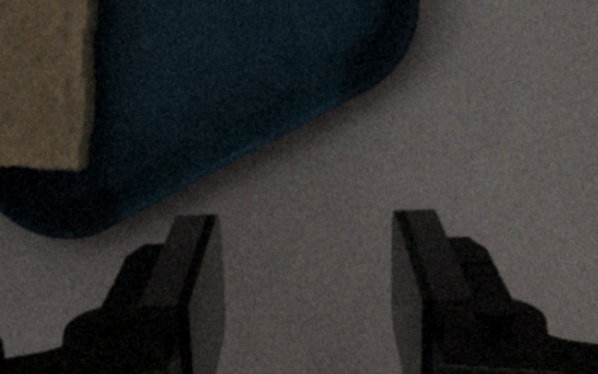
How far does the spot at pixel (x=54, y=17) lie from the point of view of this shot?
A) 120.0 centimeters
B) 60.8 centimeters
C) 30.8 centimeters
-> C
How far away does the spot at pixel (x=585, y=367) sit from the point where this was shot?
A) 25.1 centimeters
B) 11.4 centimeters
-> B
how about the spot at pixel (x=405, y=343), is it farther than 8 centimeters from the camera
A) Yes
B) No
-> A
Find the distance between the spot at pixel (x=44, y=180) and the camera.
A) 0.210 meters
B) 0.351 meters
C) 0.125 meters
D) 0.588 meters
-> B
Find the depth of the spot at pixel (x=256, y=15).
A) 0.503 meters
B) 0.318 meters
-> B
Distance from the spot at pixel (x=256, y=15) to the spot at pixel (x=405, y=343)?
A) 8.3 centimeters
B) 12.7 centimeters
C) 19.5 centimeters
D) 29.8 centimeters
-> C
